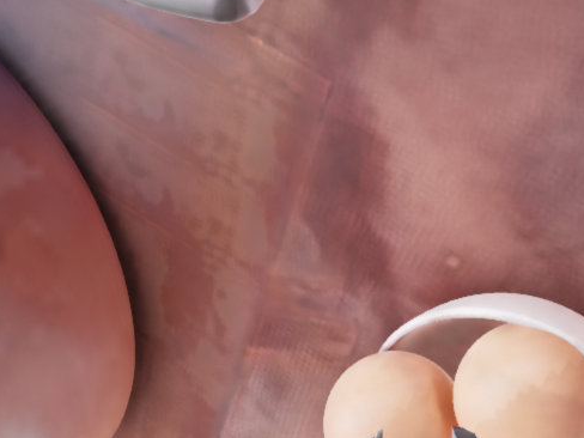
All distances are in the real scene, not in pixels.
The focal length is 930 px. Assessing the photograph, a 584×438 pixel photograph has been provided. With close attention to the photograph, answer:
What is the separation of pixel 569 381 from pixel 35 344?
21.1 centimetres

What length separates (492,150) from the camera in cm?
30.0

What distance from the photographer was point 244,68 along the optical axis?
339mm

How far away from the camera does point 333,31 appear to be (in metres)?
0.312

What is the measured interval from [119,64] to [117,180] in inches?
2.14

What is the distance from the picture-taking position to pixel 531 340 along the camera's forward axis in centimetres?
26.4

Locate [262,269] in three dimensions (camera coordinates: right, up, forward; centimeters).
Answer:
(-1.2, -2.1, 38.2)

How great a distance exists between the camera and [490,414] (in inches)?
10.23

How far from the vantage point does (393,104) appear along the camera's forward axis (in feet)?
1.025

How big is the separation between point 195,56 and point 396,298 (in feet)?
0.384

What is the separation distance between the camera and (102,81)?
38.0 cm

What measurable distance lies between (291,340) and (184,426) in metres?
0.100

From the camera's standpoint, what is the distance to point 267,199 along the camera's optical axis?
36.2cm

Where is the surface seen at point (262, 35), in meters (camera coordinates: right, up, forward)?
(-0.010, 0.064, 0.328)

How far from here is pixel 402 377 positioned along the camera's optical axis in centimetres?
28.5

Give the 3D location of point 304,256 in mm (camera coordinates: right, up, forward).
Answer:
(5, -15, 366)
